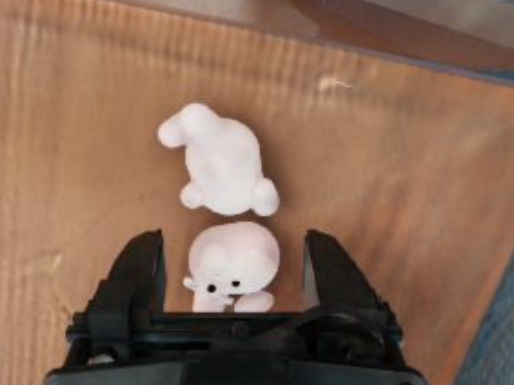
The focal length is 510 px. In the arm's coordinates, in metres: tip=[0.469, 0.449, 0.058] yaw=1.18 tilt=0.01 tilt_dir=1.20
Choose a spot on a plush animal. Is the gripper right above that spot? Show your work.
Plush animal: at (215, 160)
Spot straight below the gripper: (234, 233)
Error right in the image ≈ -0.007 m
Error up in the image ≈ 0.036 m
Image right, in the arm's axes = (cos(yaw), sin(yaw)) = (cos(1.18), sin(1.18)) = (0.381, 0.925)
Image up, in the arm's axes = (-sin(yaw), cos(yaw)) = (-0.925, 0.381)
Move = error right · image right + error up · image up = -0.007 · (0.381, 0.925) + 0.036 · (-0.925, 0.381) = (-0.036, 0.007) m
New position = tip + move = (0.469, 0.449) + (-0.036, 0.007) = (0.433, 0.456) m
Distance to move = √((-0.036)² + 0.007²) = 0.037 m
Lined up (within 0.02 m)? 0.037 ≥ 0.02, so no
